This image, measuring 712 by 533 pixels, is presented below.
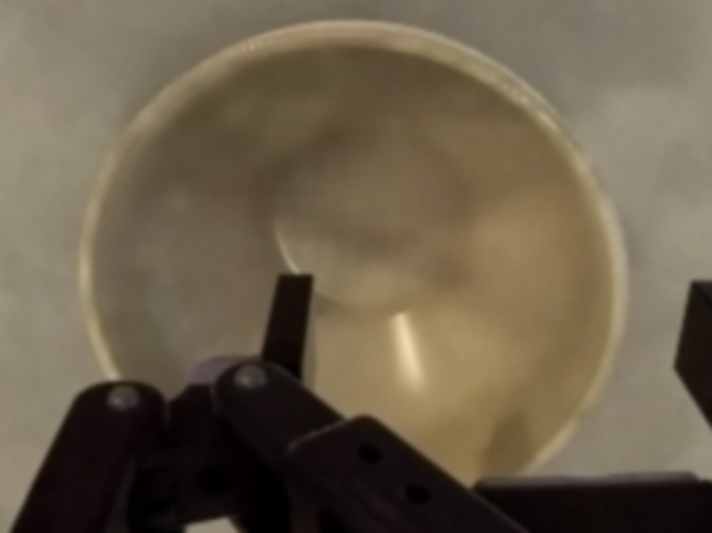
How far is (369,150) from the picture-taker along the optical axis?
261 millimetres

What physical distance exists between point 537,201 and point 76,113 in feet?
0.53

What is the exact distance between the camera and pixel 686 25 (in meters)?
0.24

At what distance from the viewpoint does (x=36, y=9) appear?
0.26m

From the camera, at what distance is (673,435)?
0.30m

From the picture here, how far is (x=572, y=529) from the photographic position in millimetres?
87

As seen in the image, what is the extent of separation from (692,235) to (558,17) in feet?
0.30

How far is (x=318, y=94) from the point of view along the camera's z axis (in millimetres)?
239

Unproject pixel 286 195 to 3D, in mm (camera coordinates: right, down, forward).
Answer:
(-24, -24, 270)

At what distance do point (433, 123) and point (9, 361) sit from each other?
20.5cm

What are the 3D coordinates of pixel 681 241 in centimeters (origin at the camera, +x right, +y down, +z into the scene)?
(11.7, -1.0, 27.0)

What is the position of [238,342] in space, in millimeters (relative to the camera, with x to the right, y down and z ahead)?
(-41, 26, 272)

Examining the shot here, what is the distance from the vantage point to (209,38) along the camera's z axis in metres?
0.26

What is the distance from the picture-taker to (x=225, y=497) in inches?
4.52

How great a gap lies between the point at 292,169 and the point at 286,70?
0.152ft

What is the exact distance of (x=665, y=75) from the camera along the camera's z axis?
24.7cm
